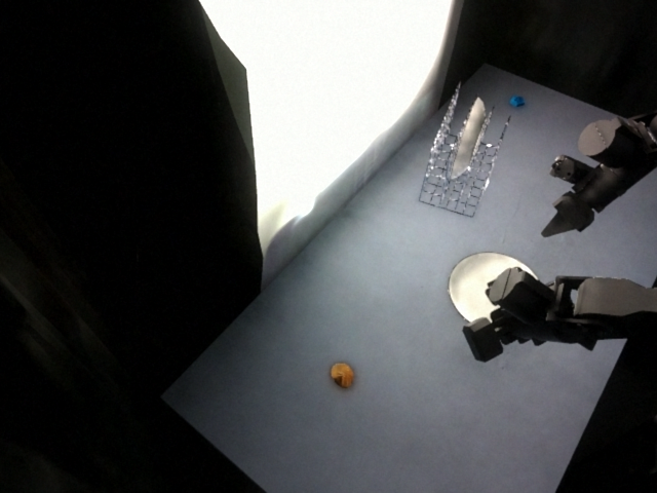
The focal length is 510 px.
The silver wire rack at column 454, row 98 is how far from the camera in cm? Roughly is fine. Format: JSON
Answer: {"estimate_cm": 110}
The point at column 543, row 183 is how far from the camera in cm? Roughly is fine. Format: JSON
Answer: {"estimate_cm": 116}
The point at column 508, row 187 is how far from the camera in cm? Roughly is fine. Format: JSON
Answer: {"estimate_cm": 115}
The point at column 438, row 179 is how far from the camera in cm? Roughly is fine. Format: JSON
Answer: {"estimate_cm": 117}
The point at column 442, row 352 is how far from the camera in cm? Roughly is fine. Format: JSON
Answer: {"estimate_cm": 92}
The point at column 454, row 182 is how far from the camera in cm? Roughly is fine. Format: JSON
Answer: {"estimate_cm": 116}
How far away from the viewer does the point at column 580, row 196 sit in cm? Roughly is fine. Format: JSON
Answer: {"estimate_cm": 85}
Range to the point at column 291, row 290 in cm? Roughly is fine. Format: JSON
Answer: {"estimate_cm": 100}
